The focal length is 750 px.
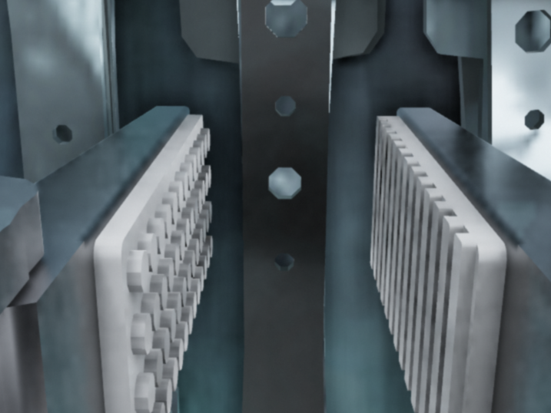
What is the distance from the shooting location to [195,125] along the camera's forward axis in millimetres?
95

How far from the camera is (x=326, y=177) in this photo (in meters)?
0.11

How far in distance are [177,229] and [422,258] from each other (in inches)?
1.03

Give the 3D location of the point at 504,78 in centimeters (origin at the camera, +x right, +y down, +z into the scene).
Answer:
(3.1, -1.8, 10.2)

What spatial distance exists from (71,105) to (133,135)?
25 mm

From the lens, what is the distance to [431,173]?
2.83 inches

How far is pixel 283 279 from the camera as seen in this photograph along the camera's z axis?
0.362ft

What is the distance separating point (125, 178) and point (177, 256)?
10mm

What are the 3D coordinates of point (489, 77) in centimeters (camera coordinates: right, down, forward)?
(3.0, -1.8, 10.3)

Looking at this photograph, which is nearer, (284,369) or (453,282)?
(453,282)

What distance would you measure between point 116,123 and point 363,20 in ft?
0.13

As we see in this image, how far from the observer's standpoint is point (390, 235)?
8.8 cm

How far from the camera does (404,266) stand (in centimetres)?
7.8

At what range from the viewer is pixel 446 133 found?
86 millimetres

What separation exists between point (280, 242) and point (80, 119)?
0.110 ft

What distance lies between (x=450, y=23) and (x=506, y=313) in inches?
2.37

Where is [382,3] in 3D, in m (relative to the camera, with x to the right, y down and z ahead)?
(0.015, -0.029, 0.108)

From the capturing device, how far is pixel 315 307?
0.366 feet

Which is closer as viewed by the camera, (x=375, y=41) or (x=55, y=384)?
(x=55, y=384)

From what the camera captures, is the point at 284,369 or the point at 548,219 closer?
the point at 548,219

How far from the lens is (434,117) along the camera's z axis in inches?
3.76
